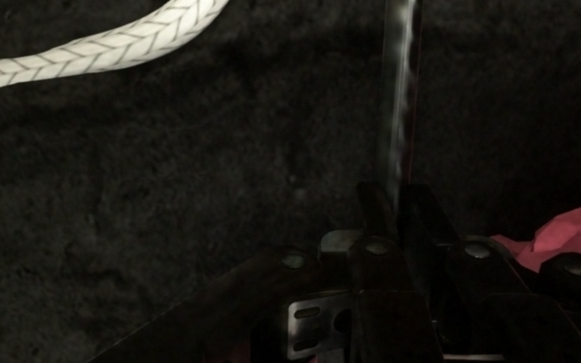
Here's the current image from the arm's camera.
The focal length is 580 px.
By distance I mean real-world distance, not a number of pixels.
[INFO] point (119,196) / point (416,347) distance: 14.6 cm
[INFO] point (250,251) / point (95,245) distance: 5.7 cm
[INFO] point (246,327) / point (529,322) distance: 4.8 cm
